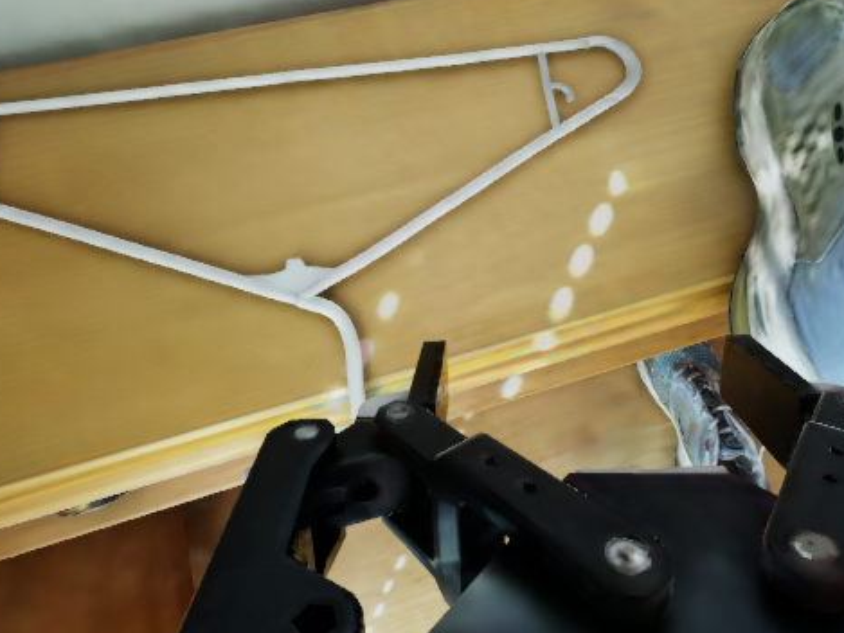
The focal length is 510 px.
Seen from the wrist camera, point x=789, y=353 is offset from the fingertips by 112 millimetres right.
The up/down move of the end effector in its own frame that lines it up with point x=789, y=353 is 32 millimetres down.
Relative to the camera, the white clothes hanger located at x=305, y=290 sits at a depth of 258 millimetres.
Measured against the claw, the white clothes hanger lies left.
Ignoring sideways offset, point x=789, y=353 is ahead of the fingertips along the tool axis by 57 millimetres.
